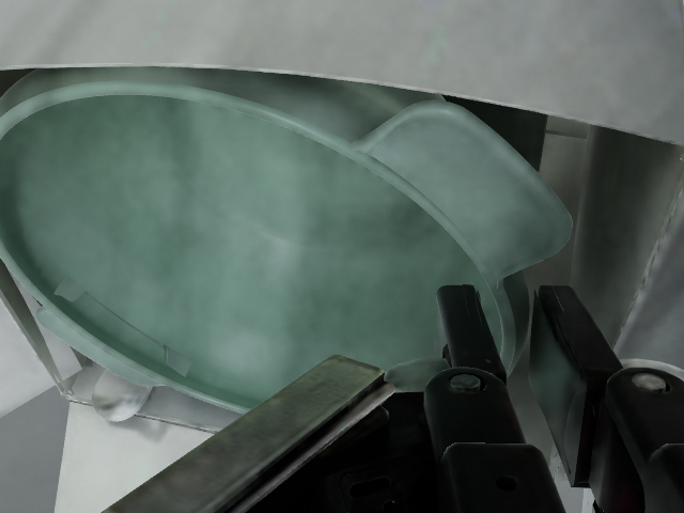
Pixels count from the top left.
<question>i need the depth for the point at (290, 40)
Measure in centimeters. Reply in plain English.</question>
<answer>The camera is 13.6 centimeters from the point at (290, 40).</answer>
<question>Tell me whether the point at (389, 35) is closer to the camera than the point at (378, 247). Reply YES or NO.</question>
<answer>YES</answer>
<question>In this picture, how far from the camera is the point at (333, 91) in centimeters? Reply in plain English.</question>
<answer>Its depth is about 13.9 centimeters.</answer>
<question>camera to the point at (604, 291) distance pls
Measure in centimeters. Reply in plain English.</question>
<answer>Depth: 18.4 centimeters.</answer>
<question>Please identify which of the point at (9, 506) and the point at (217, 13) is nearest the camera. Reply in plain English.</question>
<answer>That would be the point at (217, 13).</answer>
